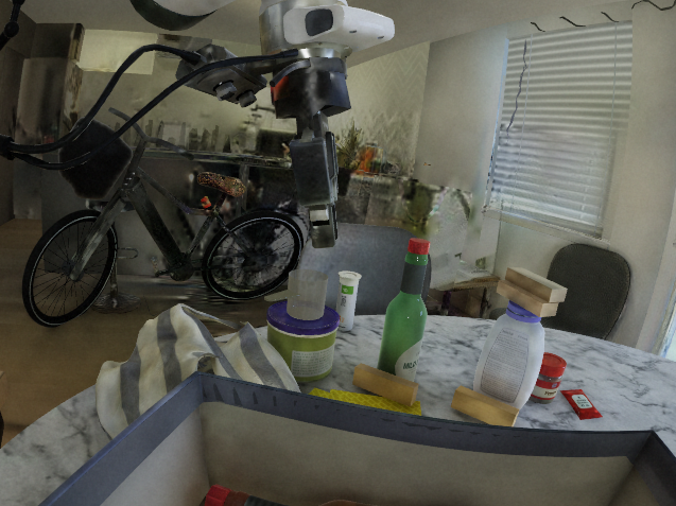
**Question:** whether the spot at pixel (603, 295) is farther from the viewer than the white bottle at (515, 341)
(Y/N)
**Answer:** Y

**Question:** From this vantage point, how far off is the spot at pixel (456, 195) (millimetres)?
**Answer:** 1752

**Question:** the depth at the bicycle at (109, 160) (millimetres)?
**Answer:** 1431

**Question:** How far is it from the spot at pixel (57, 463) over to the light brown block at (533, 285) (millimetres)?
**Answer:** 478

